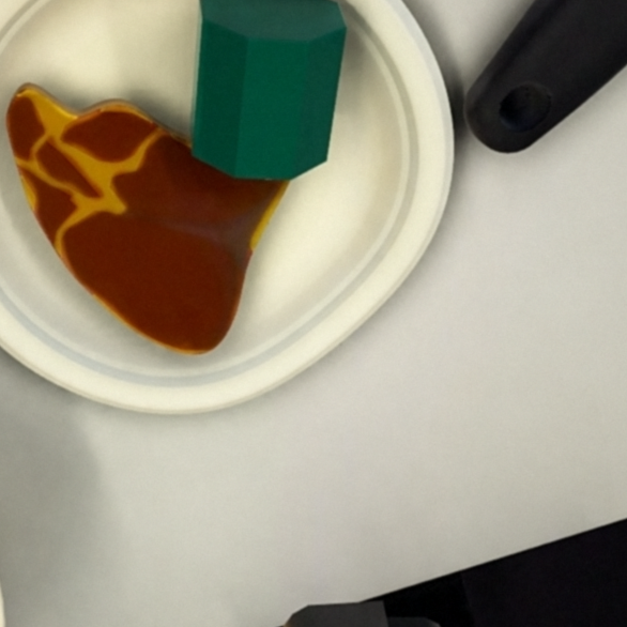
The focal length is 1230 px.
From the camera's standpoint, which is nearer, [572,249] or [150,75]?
[150,75]

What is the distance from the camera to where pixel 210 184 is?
0.350 meters

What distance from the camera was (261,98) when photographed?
0.312m

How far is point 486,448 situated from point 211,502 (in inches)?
3.73

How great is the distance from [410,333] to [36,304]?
0.390 ft

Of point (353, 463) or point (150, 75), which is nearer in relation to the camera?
point (150, 75)

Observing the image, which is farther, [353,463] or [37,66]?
[353,463]

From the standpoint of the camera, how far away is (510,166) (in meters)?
0.377

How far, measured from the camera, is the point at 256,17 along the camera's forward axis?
0.312 meters

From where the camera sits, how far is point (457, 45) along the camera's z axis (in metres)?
0.358

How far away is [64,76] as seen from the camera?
34.3 cm

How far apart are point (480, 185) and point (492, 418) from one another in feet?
0.273

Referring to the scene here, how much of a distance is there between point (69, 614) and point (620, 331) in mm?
211

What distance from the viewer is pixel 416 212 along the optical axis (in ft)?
1.186

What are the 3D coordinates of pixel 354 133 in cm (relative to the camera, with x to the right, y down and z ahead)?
(1.2, -5.3, 36.2)

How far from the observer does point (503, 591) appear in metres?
1.411

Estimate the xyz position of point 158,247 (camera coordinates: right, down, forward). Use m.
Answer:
(-0.045, -0.019, 0.353)

